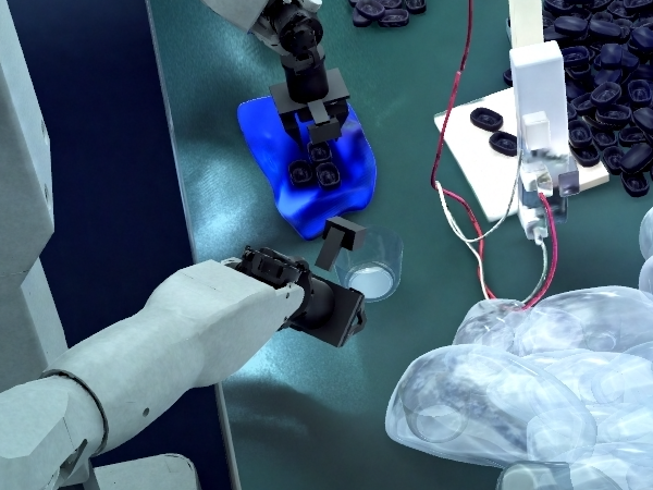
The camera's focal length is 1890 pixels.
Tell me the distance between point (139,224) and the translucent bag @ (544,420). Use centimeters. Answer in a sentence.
The distance separating point (139,224) and the translucent bag @ (544,420) is roughly 175cm.
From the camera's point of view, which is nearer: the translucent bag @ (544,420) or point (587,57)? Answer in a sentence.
Of the translucent bag @ (544,420) and point (587,57), the lower depth value goes to the translucent bag @ (544,420).
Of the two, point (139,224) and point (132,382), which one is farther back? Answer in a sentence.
Of point (139,224) and point (132,382), the one with the larger depth is point (139,224).
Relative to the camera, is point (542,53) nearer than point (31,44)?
Yes
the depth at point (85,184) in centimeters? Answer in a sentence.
Point (85,184) has a depth from the camera of 392cm.
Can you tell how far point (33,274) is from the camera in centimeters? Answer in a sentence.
The distance from the camera to point (33,274) is 242cm.
